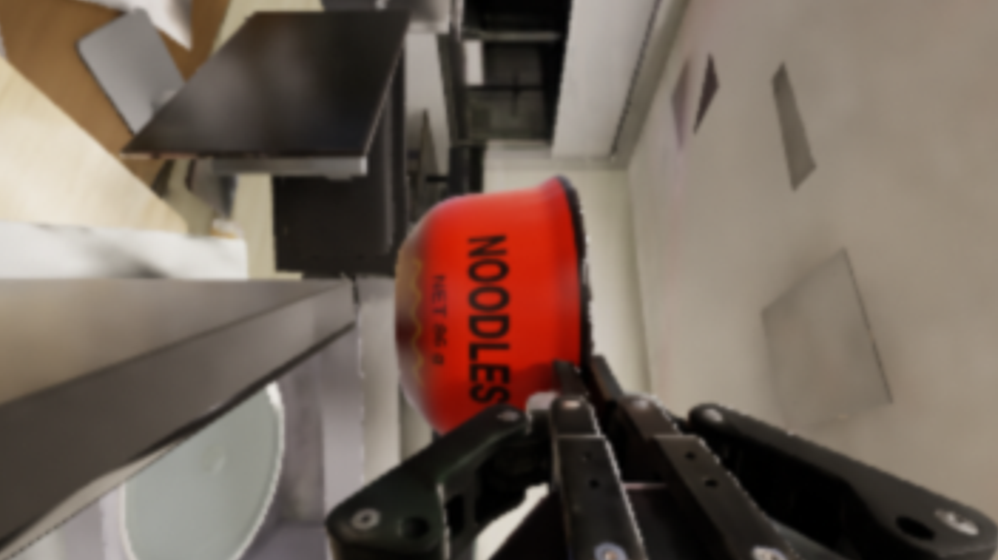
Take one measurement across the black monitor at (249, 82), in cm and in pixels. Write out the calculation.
True size ≈ 51.2 cm
Edge pixels: (96, 82), (389, 82)
Size in the image = 389 - 96 = 293 px
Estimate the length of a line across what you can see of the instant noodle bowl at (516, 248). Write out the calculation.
True size ≈ 8.0 cm
Edge pixels: (395, 327), (590, 284)
Size in the image = √((590 - 395)² + (327 - 284)²) = 200 px
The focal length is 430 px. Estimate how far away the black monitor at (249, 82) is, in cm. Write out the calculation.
Distance = focal length × true size / size in the image = 430 × 51.2 / 293 = 75.1 cm
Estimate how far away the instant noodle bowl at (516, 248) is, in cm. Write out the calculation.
Distance = focal length × true size / size in the image = 430 × 8.0 / 200 = 17.2 cm
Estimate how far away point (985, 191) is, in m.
1.19
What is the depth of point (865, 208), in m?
1.58
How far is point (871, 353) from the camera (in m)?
1.53
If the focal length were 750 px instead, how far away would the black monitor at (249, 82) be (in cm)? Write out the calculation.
Distance = focal length × true size / size in the image = 750 × 51.2 / 293 = 131.1 cm
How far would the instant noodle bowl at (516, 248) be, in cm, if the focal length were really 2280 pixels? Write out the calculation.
Distance = focal length × true size / size in the image = 2280 × 8.0 / 200 = 91.2 cm
